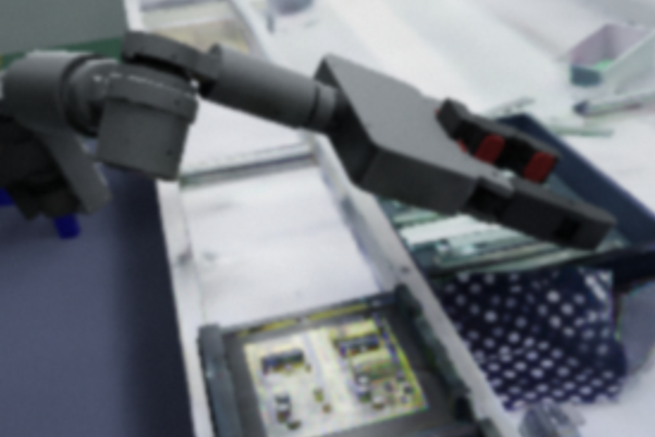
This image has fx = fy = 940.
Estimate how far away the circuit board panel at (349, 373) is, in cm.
79.4
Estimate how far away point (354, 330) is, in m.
0.834
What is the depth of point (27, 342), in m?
2.411
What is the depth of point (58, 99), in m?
0.782
